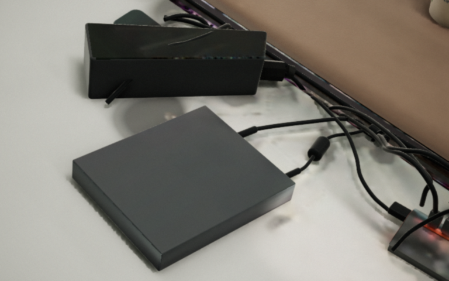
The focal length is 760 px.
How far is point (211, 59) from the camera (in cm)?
84.0
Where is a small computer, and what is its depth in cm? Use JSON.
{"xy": [168, 171], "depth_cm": 73.0}
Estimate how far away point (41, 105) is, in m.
0.82
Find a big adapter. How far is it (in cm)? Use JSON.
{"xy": [213, 56], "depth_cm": 84.2}
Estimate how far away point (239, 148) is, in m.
0.77
